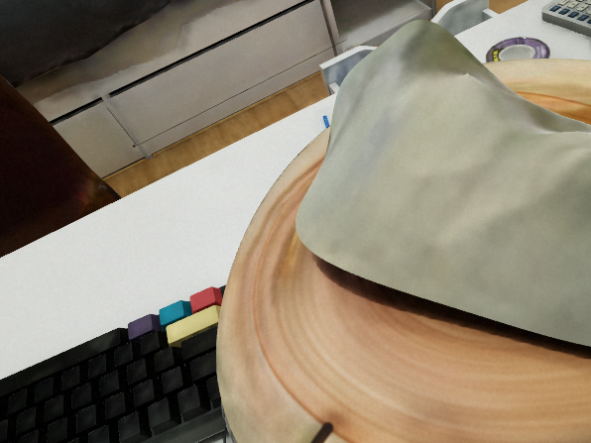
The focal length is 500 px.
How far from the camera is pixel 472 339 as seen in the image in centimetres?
24.1

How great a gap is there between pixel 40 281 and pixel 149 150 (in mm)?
1420

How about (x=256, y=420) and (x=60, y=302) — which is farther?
(x=60, y=302)

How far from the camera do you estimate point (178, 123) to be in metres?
1.804

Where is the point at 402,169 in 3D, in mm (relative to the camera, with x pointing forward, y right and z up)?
(264, 57, 27)

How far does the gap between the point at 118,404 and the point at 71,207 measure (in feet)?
2.444

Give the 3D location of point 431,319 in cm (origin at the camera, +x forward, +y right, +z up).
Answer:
(25.6, 7.1, -5.1)

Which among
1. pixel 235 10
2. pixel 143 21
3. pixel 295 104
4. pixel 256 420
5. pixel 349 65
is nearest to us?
pixel 256 420

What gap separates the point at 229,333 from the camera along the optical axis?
294mm

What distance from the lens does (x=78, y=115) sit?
1665 mm

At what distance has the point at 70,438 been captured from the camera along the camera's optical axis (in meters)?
0.318

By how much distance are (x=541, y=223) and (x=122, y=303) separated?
1.072 ft

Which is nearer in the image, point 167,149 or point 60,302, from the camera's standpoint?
point 60,302

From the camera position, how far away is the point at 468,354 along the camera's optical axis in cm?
23.7

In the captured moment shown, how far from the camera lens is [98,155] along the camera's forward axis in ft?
5.822

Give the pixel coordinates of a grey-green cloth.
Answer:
(589,267)

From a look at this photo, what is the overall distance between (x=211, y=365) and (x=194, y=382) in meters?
0.014

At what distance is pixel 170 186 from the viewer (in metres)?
0.501
